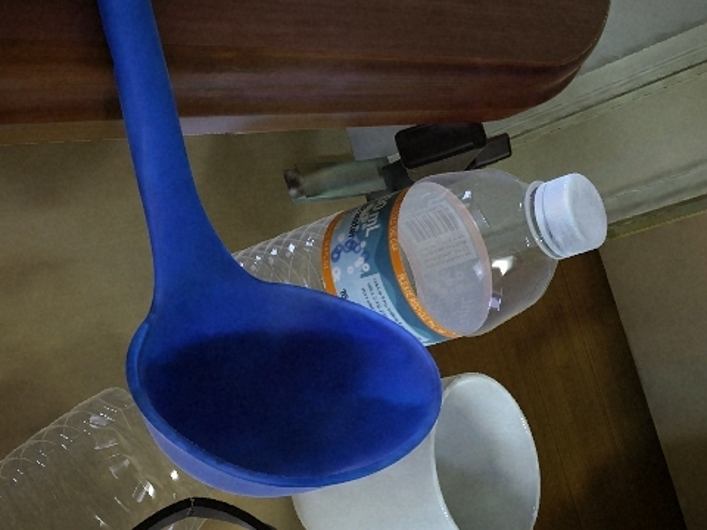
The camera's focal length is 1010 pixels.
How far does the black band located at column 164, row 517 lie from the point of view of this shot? 0.147 m
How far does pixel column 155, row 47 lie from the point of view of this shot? 0.267 m
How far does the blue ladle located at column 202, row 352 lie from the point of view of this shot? 0.277 m
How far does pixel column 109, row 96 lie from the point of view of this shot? 0.282 m
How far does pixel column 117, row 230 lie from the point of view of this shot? 0.454 m
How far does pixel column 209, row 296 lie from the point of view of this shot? 0.275 m
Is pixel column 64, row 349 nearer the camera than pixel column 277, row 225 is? yes
